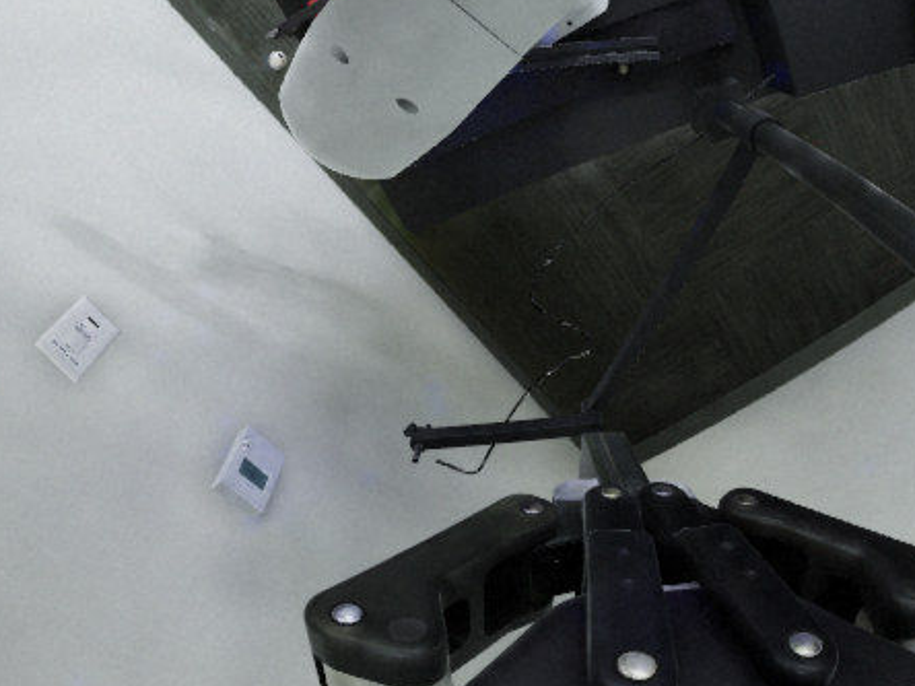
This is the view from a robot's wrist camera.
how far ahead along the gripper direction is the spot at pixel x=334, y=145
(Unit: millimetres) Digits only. 155
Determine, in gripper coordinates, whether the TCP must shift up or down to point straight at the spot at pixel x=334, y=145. up
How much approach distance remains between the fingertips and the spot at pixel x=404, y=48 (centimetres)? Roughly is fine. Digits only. 13
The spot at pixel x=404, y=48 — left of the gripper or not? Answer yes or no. Yes.
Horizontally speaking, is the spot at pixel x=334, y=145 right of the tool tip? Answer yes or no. No.
